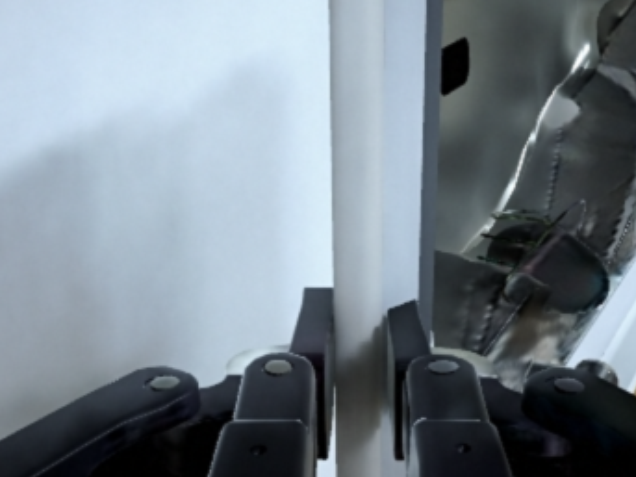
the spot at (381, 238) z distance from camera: 14.1 cm
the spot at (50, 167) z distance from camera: 23.3 cm
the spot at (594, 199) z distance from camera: 96.3 cm
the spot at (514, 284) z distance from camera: 67.6 cm
